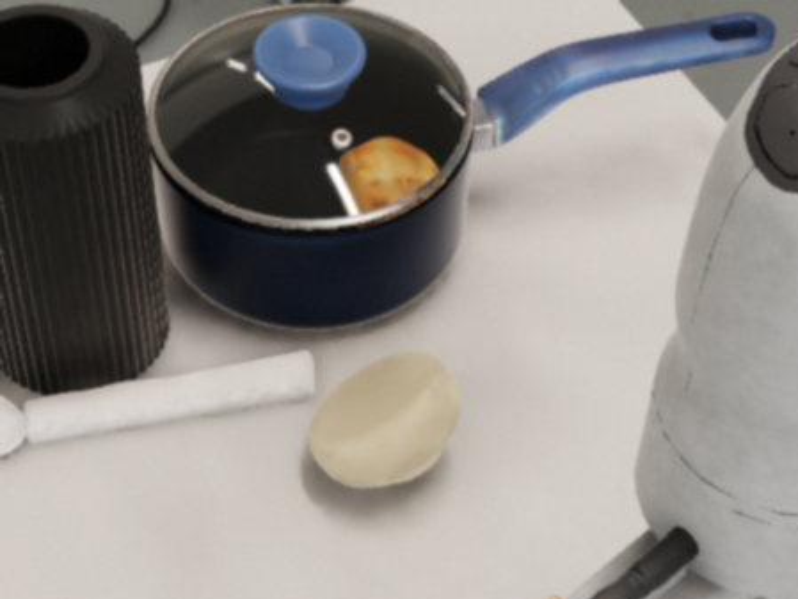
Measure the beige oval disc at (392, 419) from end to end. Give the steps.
True size ~ 7.7 cm
Opposite edges: (316, 458), (458, 387)
Apparent size = sqrt((458 - 316)**2 + (458 - 387)**2) = 159 px
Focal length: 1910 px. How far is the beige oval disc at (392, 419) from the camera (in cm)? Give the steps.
Distance from the camera = focal length * true size / apparent size = 1910 * 7.7 / 159 = 92.5 cm
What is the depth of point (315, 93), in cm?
95.6
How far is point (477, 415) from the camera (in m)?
0.987
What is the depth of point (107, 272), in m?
0.923
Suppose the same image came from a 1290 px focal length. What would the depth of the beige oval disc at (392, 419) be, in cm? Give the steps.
Distance from the camera = focal length * true size / apparent size = 1290 * 7.7 / 159 = 62.5 cm
